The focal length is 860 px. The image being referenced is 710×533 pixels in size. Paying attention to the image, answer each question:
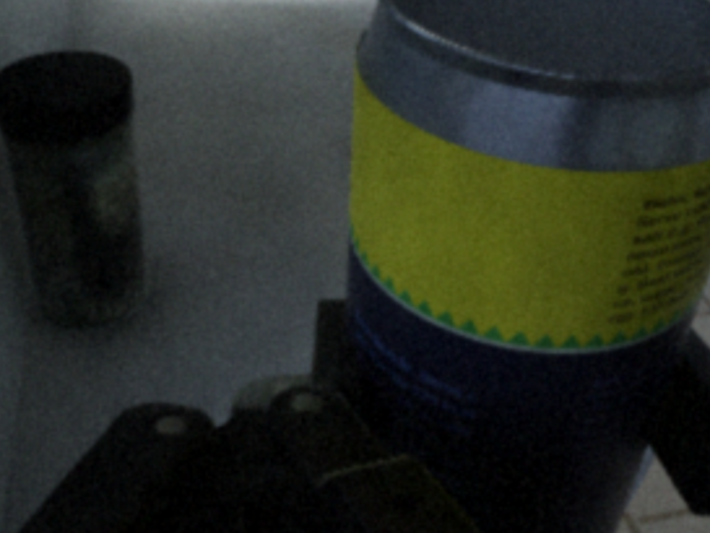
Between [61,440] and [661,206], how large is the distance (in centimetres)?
22.6

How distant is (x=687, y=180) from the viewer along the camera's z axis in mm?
103

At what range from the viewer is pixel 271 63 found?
0.50m

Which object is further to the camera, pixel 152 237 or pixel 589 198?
pixel 152 237

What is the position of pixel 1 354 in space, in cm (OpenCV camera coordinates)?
(-11.0, 2.7, 27.1)

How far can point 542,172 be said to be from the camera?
0.10 meters

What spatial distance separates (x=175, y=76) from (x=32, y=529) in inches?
16.25

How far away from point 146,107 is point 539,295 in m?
0.37

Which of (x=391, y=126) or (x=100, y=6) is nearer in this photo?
(x=391, y=126)

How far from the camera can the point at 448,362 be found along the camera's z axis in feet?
0.41

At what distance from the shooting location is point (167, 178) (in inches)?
15.69

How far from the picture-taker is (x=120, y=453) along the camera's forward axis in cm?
10.8

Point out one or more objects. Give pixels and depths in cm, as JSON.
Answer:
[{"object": "small jar", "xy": [68, 191], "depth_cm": 27.7}]

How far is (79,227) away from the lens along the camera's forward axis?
28.6 centimetres

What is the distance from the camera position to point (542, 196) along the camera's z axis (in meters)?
0.10

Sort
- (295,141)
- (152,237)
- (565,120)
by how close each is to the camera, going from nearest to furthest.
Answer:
(565,120)
(152,237)
(295,141)

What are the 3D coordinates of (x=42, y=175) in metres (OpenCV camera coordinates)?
(-0.099, -0.029, 0.273)
